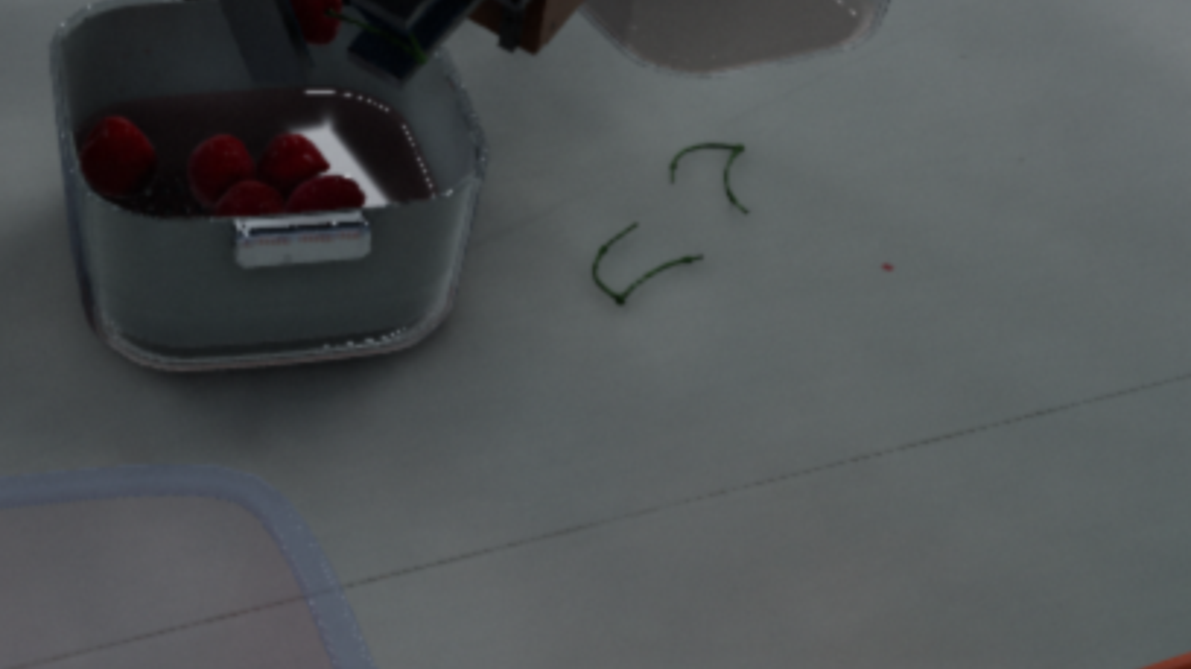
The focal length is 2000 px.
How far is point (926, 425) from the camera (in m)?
0.72
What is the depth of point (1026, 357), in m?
0.76
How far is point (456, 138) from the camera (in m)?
0.75
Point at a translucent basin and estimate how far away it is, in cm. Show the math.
Location: (164, 278)
Endpoints: (64, 182), (481, 182)
Size in the image = 481 - 64 = 417 px
Actual size ~ 14.6 cm
Distance = focal length * actual size / size in the image = 2000 * 14.6 / 417 = 70.0 cm
